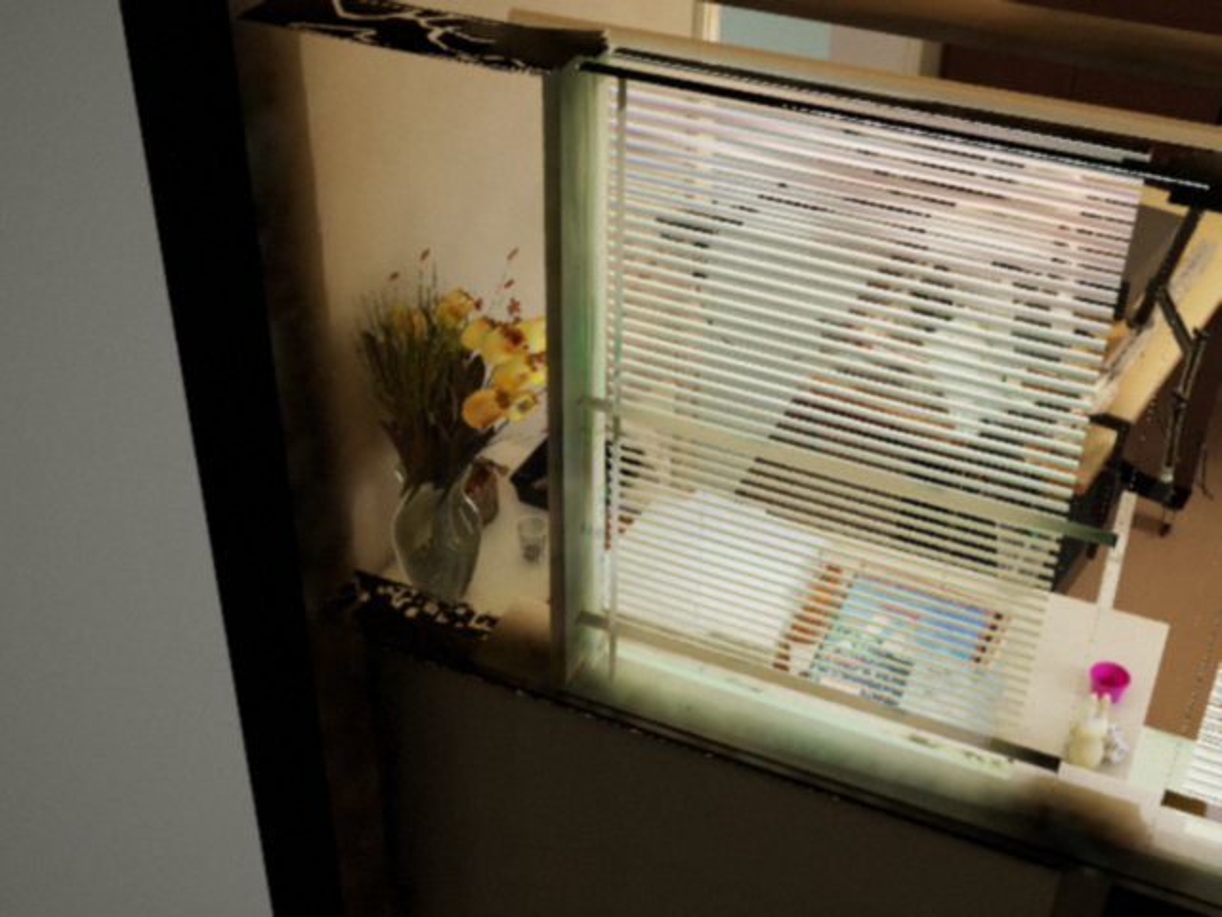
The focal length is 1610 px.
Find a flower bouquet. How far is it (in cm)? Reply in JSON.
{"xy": [449, 405], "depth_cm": 219.8}
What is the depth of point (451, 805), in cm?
261.3
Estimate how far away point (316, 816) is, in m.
2.546
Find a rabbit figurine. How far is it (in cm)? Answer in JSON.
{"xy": [1087, 721], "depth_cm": 212.3}
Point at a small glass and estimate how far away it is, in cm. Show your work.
Location: (529, 526)
Edges: (531, 515), (531, 563)
Size in pixels = 563 - 515 = 48 px
True size ≈ 7.4 cm
Depth = focal length · true size / size in pixels = 1610 · 7.4 / 48 = 248.2 cm
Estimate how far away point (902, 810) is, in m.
2.025
